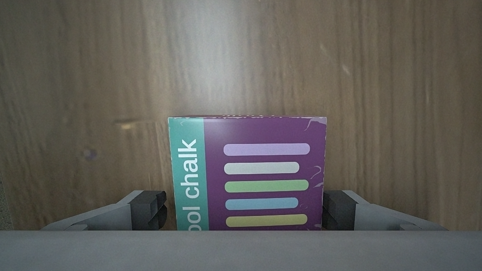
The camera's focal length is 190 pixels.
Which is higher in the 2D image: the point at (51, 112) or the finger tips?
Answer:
the point at (51, 112)
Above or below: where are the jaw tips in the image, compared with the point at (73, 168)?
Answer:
below
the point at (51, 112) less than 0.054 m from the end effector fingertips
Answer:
no
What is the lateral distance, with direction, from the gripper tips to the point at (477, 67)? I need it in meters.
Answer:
right: 0.139
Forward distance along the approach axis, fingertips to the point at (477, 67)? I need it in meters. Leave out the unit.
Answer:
0.023
